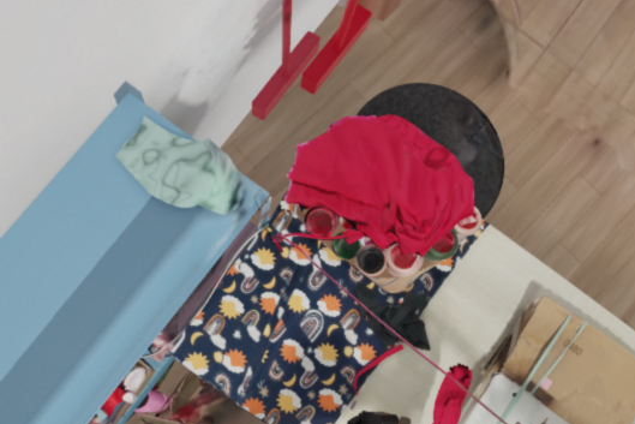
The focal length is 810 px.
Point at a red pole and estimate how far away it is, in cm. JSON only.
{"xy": [355, 22], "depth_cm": 232.8}
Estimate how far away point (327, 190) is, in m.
1.39
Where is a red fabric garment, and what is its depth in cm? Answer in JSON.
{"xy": [447, 393], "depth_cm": 121.8}
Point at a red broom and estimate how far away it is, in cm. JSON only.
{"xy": [310, 45], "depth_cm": 229.1}
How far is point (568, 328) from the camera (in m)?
1.46
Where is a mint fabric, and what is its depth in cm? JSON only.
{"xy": [203, 168], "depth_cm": 133.1}
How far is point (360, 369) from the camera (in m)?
1.47
